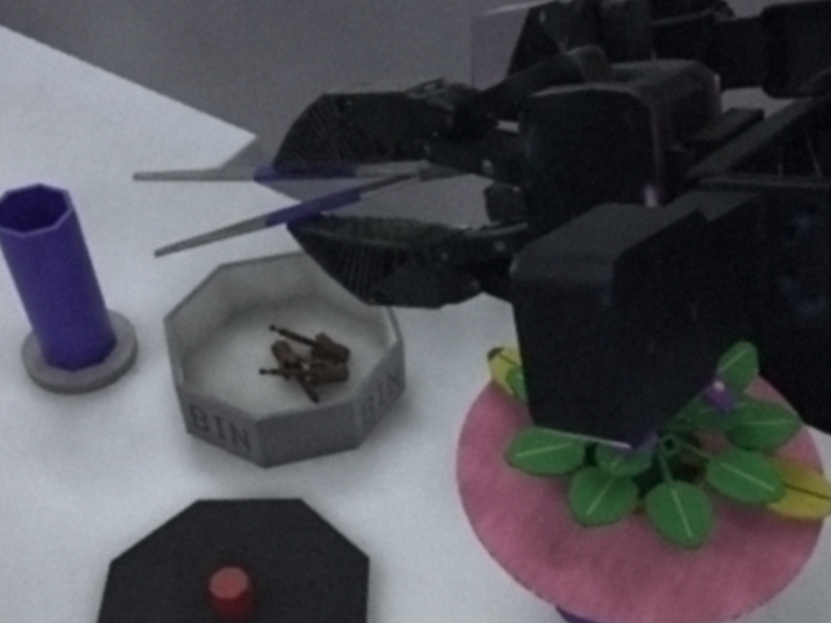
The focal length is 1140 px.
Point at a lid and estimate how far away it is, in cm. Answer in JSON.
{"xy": [209, 593], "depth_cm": 66.0}
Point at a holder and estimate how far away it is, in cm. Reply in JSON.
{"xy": [58, 362], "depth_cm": 75.9}
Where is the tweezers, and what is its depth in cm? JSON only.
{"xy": [348, 195], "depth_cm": 44.5}
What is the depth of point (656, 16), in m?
0.658
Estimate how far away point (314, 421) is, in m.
0.714
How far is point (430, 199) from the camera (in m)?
2.109
